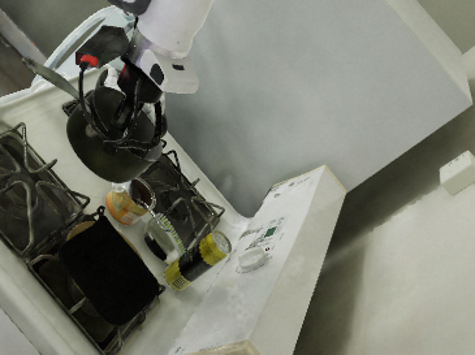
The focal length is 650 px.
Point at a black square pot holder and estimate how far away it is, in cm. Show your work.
Location: (116, 263)
Edges: (80, 232), (140, 311)
Size in pixels = √((140 − 80)² + (311 − 232)²) = 99 px
Real size ≈ 17.2 cm
Depth = focal length × real size ÷ size in pixels = 650 × 17.2 ÷ 99 = 112.9 cm
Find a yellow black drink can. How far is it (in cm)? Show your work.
Location: (186, 263)
Edges: (166, 285), (227, 237)
Size in pixels = √((227 − 166)² + (285 − 237)²) = 78 px
Real size ≈ 15.8 cm
Depth = focal length × real size ÷ size in pixels = 650 × 15.8 ÷ 78 = 131.7 cm
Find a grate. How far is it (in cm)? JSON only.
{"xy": [24, 129], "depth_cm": 124.2}
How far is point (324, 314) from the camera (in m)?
1.41
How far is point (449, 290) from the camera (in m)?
1.10
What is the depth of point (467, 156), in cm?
144.0
